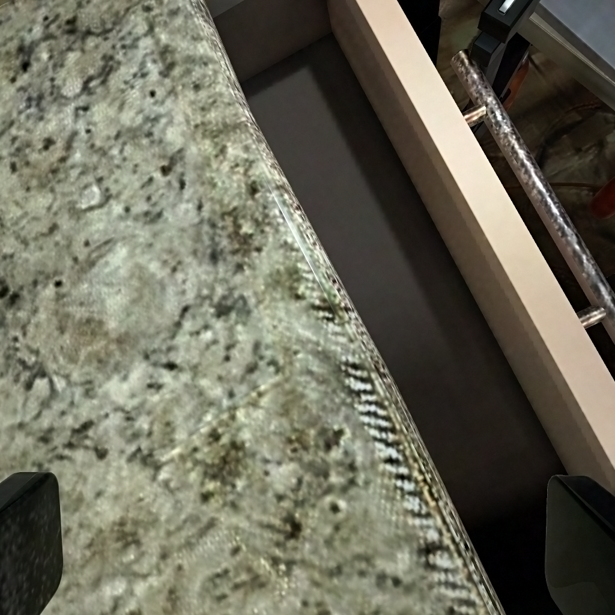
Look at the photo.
The z-distance from the camera to the point at (475, 149) is 231 mm.
Looking at the point at (495, 403) and the point at (165, 262), what sits nearer the lens is the point at (165, 262).
The camera is separated from the point at (580, 435) by 229 mm.
The distance from the point at (74, 299) to the point at (165, 262) is 45 mm.
The point at (358, 139) appears at a camera distance of 336 mm.
Of the point at (478, 377) and the point at (74, 299), the shallower in depth is the point at (74, 299).
Taking depth into account, the point at (495, 403) and the point at (478, 377) are 19 mm apart.
Between the point at (580, 435) and the point at (475, 149), the distance is 145 mm.
